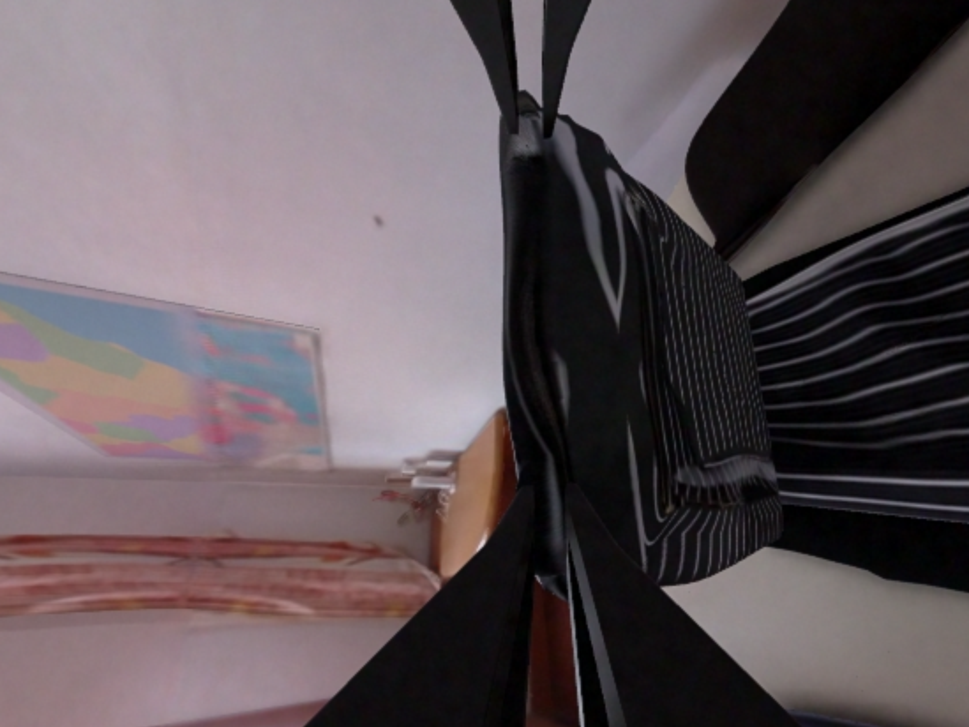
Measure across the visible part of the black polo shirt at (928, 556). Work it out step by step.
Actual size ≈ 3.9 cm
Edge pixels: (923, 585), (935, 520)
Size in pixels = √((935 - 923)² + (585 - 520)²) = 66 px
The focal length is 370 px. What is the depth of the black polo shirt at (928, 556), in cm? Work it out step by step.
Distance from the camera = focal length × actual size / size in pixels = 370 × 3.9 / 66 = 21.9 cm
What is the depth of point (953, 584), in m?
0.206
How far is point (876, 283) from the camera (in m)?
0.234
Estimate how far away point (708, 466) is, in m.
0.164
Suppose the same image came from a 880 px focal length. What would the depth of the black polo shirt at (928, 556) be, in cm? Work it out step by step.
Distance from the camera = focal length × actual size / size in pixels = 880 × 3.9 / 66 = 52.0 cm
